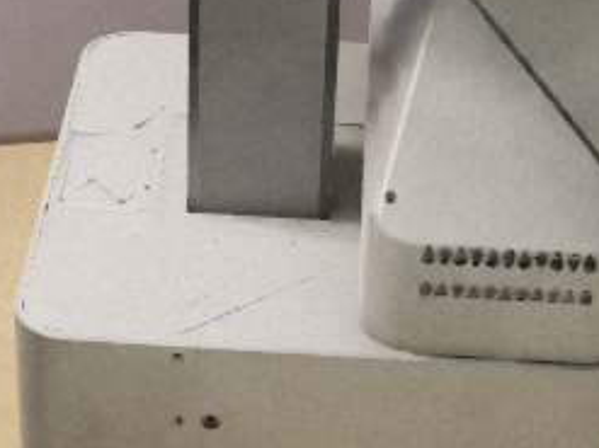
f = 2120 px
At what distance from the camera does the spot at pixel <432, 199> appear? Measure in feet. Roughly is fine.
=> 5 feet
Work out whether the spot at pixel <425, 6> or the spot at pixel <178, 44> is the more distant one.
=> the spot at pixel <178, 44>
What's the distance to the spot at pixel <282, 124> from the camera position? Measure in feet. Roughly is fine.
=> 6 feet
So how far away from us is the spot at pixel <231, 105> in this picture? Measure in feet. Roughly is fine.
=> 6 feet
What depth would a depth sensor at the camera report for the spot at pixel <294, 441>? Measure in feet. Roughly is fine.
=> 6 feet
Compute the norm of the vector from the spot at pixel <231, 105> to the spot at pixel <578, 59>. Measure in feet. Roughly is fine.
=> 1 foot
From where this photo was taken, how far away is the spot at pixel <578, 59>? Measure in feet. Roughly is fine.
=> 5 feet
